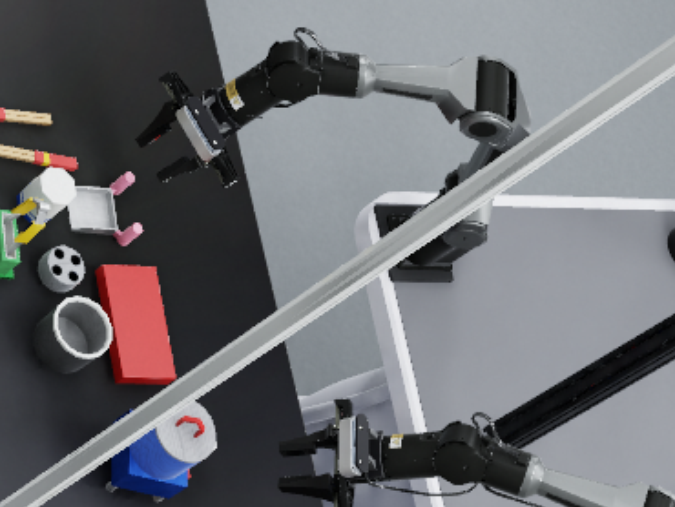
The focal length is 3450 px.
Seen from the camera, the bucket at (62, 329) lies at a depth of 4.40 meters.
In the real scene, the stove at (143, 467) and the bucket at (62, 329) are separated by 0.22 meters, point to point.
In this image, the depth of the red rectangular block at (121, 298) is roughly 4.44 meters.
